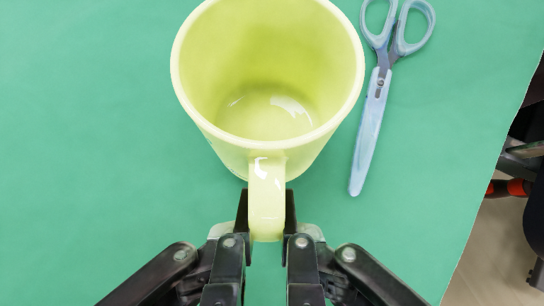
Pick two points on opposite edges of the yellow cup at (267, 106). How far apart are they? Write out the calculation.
Real size ≈ 7.8 cm
Opposite edges: (206, 139), (363, 56)
Apparent size = √((363 − 206)² + (139 − 56)²) = 178 px
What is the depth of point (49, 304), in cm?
18.4
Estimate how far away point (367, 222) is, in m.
0.20
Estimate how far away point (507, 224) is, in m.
0.91
